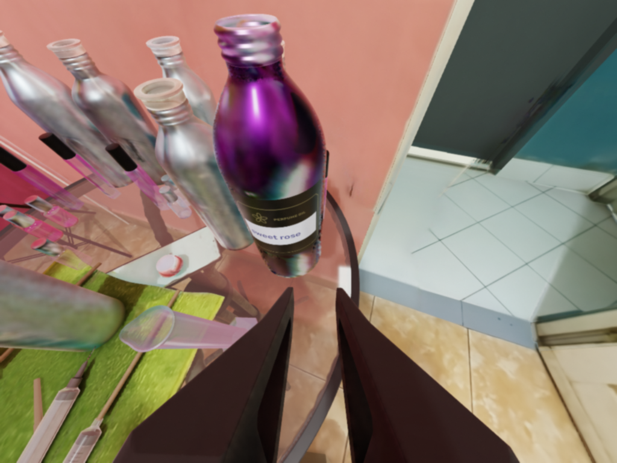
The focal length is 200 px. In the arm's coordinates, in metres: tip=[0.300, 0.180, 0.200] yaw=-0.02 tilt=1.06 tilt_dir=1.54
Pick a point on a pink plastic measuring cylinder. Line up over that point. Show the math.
Pink plastic measuring cylinder: at (199, 332)
Going straight down, the gripper lands at: (313, 334)
Gap right in the image: about -0.081 m
Gap up in the image: about -0.014 m
Image right, in the arm's axes = (cos(yaw), sin(yaw)) = (cos(-0.02), sin(-0.02)) = (1.000, -0.020)
Image up, in the arm's axes = (-sin(yaw), cos(yaw)) = (0.020, 1.000)
Move = gap right * image right + gap up * image up = -0.081 * (1.000, -0.020) + (-0.014) * (0.020, 1.000) = (-0.081, -0.012) m
Goal = tip + move = (0.300, 0.180) + (-0.081, -0.012) = (0.219, 0.168) m
Length of the move = sqrt((-0.081)^2 + (-0.012)^2) = 0.082 m
Lined up already (within 0.02 m)? 0.082 >= 0.02, so no
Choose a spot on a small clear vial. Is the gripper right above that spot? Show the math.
Small clear vial: at (68, 254)
Going straight down, the gripper lands at: (313, 334)
Gap right in the image: about -0.342 m
Gap up in the image: about 0.091 m
Image right, in the arm's axes = (cos(yaw), sin(yaw)) = (cos(-0.02), sin(-0.02)) = (1.000, -0.020)
Image up, in the arm's axes = (-sin(yaw), cos(yaw)) = (0.020, 1.000)
Move = gap right * image right + gap up * image up = -0.342 * (1.000, -0.020) + 0.091 * (0.020, 1.000) = (-0.340, 0.098) m
Goal = tip + move = (0.300, 0.180) + (-0.340, 0.098) = (-0.040, 0.278) m
Length of the move = sqrt((-0.340)^2 + 0.098^2) = 0.354 m
Lined up (within 0.02 m)? 0.354 >= 0.02, so no
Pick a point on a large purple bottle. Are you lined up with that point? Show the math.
Large purple bottle: at (263, 98)
Going straight down, the gripper lands at: (313, 334)
Gap right in the image: about -0.031 m
Gap up in the image: about 0.097 m
Image right, in the arm's axes = (cos(yaw), sin(yaw)) = (cos(-0.02), sin(-0.02)) = (1.000, -0.020)
Image up, in the arm's axes = (-sin(yaw), cos(yaw)) = (0.020, 1.000)
Move = gap right * image right + gap up * image up = -0.031 * (1.000, -0.020) + 0.097 * (0.020, 1.000) = (-0.029, 0.098) m
Goal = tip + move = (0.300, 0.180) + (-0.029, 0.098) = (0.271, 0.278) m
Length of the move = sqrt((-0.029)^2 + 0.098^2) = 0.102 m
Lined up (within 0.02 m)? 0.102 >= 0.02, so no
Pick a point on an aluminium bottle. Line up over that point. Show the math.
Aluminium bottle: at (33, 318)
Going straight down, the gripper lands at: (313, 334)
Gap right in the image: about -0.249 m
Gap up in the image: about -0.002 m
Image right, in the arm's axes = (cos(yaw), sin(yaw)) = (cos(-0.02), sin(-0.02)) = (1.000, -0.020)
Image up, in the arm's axes = (-sin(yaw), cos(yaw)) = (0.020, 1.000)
Move = gap right * image right + gap up * image up = -0.249 * (1.000, -0.020) + (-0.002) * (0.020, 1.000) = (-0.249, 0.003) m
Goal = tip + move = (0.300, 0.180) + (-0.249, 0.003) = (0.051, 0.183) m
Length of the move = sqrt((-0.249)^2 + 0.003^2) = 0.249 m
Lined up already (within 0.02 m)? 0.249 >= 0.02, so no
